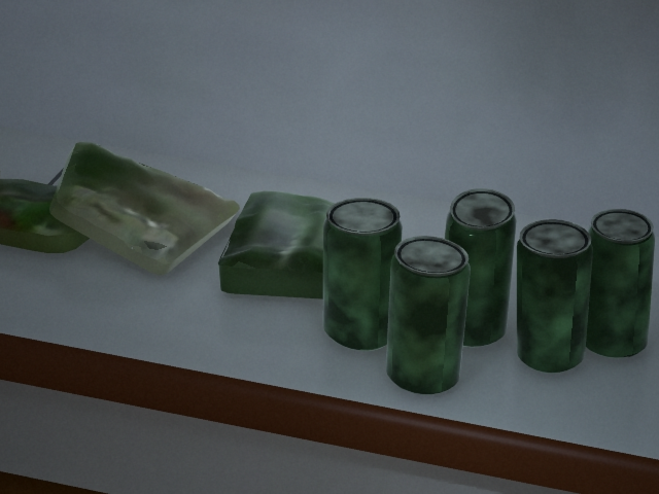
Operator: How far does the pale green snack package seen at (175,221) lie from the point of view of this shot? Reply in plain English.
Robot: It's roughly 2.24 metres from the lens.
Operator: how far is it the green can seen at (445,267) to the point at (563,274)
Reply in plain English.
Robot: 0.10 metres
